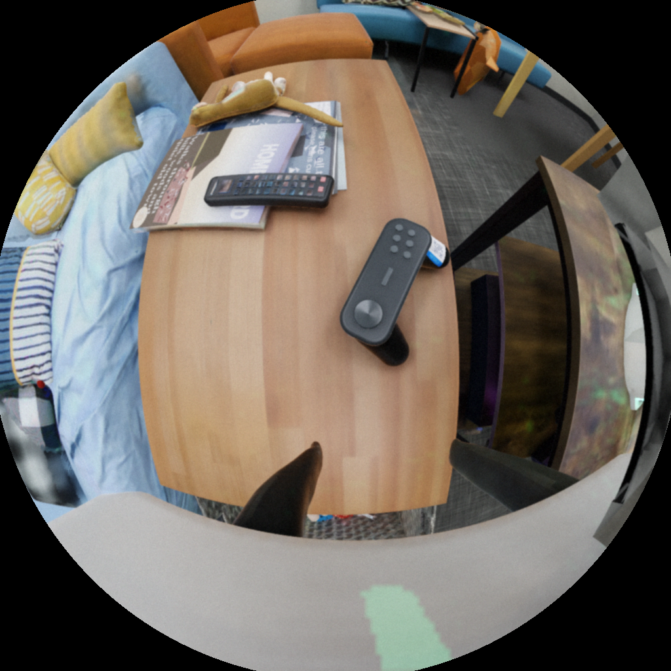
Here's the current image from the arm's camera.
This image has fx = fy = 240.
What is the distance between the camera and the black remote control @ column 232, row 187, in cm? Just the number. 24.0
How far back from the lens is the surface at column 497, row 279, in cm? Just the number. 49.5
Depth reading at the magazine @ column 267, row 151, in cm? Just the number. 26.1
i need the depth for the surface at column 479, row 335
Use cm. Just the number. 53.7
